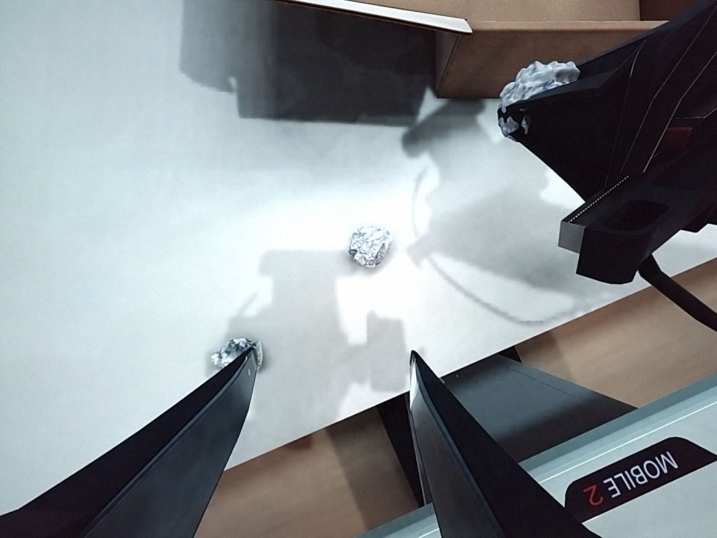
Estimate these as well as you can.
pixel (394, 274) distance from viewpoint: 209 mm
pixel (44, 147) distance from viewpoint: 217 mm
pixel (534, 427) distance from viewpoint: 411 mm
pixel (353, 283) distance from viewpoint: 208 mm
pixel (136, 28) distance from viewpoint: 222 mm
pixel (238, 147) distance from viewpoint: 216 mm
